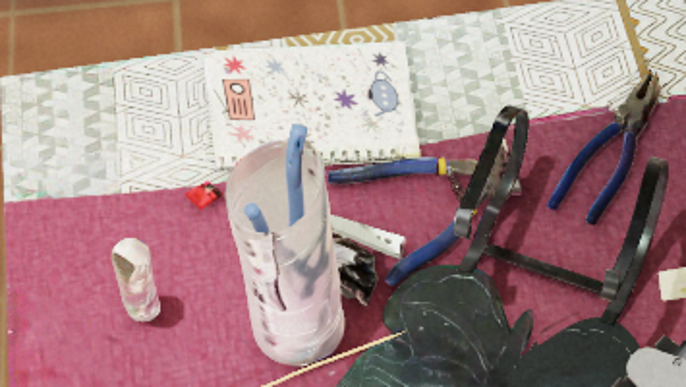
**Who is nearer to the camera, the spot at pixel x=352, y=177 or the spot at pixel x=321, y=267?
1: the spot at pixel x=321, y=267
2: the spot at pixel x=352, y=177**
1

**dist the spot at pixel x=335, y=180 to the spot at pixel x=321, y=267?
1: 0.12 meters
2: 0.22 meters**
2

**Length of the straight line joining the spot at pixel x=352, y=177 and the spot at pixel x=350, y=378?
1: 0.14 meters
2: 0.22 meters**
2

